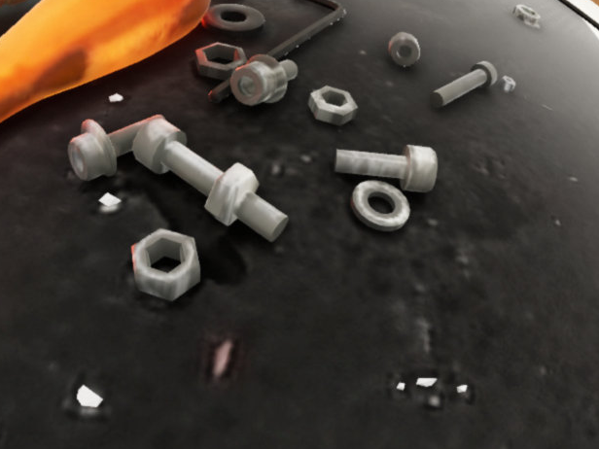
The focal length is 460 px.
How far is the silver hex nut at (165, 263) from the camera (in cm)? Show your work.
True size ≈ 1.2 cm
Edge pixels: (162, 228), (170, 301)
Apparent size = √((170 - 162)² + (301 - 228)²) = 73 px
Depth = focal length × true size / apparent size = 460 × 1.2 / 73 = 7.6 cm
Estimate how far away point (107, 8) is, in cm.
9.4
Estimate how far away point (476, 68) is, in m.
0.128
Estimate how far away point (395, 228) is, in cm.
8.7
